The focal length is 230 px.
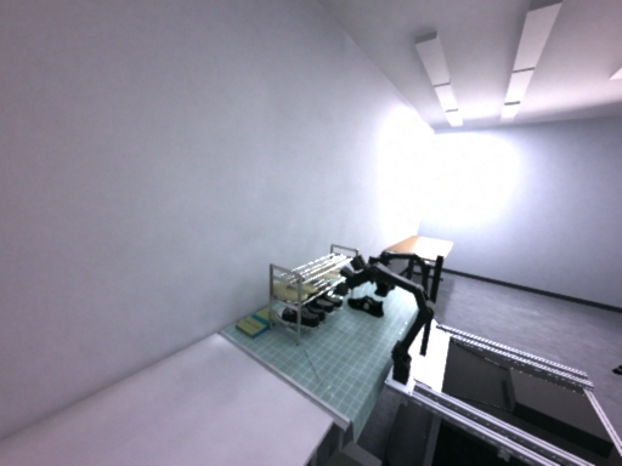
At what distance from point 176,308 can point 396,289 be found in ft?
5.401

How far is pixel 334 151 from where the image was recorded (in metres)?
1.910

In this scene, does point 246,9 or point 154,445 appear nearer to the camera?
point 154,445

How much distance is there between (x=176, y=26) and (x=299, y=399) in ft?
5.131

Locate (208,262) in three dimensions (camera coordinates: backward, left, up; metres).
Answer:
(-1.184, 0.529, -0.153)

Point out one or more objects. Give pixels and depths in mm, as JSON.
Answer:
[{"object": "black sneaker", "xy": [366, 307], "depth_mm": 1583}]

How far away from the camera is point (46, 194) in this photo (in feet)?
2.345

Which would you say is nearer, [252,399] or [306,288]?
[252,399]

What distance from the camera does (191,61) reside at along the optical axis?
0.966 metres

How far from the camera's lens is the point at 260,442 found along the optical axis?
2.507ft

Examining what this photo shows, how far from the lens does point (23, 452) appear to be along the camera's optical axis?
27.65 inches

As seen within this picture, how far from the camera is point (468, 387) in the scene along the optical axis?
1.068m

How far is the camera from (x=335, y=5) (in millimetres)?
1500

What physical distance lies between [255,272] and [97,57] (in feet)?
3.725

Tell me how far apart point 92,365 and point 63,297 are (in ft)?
0.993

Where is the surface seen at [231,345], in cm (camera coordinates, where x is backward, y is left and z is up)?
(-120.5, 41.8, -59.0)

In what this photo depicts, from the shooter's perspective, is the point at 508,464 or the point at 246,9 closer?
the point at 508,464

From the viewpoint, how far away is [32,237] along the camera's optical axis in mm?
706
